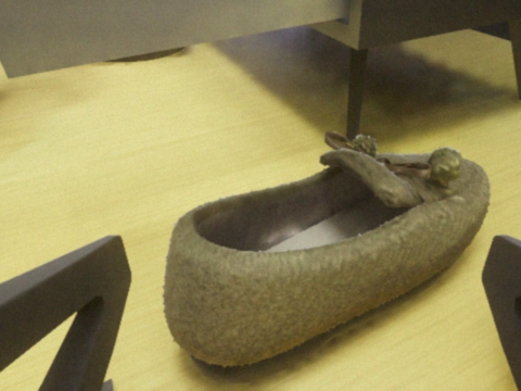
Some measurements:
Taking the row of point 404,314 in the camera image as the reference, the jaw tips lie above it.
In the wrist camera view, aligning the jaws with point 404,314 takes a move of 6.7 centimeters to the right and 13.0 centimeters down.
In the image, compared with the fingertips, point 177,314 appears lower.
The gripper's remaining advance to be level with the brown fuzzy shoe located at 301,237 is 13.3 centimeters.
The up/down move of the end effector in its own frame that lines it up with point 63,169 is 11.6 centimeters down.
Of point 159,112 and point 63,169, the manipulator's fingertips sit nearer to point 63,169.
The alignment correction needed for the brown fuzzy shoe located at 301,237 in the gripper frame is 0.3 centimeters to the right and 9.6 centimeters down.
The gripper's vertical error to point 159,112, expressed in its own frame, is 10.4 centimeters down.
